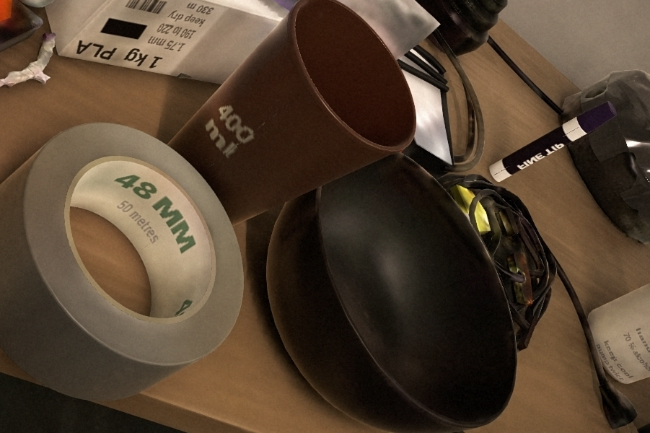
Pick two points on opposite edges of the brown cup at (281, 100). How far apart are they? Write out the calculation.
Real size ≈ 7.3 cm
Opposite edges: (246, 57), (342, 176)
Size in pixels = √((342 − 246)² + (176 − 57)²) = 153 px
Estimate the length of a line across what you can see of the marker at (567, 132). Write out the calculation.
Real size ≈ 12.3 cm
Opposite edges: (492, 176), (613, 106)
Size in pixels = √((613 − 492)² + (176 − 106)²) = 140 px
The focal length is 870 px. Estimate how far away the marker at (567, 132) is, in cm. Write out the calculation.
Distance = focal length × real size / size in pixels = 870 × 12.3 / 140 = 76.4 cm
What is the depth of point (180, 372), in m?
0.416
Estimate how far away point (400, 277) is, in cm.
56.5
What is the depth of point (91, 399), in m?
0.369
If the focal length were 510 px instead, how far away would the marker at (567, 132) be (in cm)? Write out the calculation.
Distance = focal length × real size / size in pixels = 510 × 12.3 / 140 = 44.8 cm
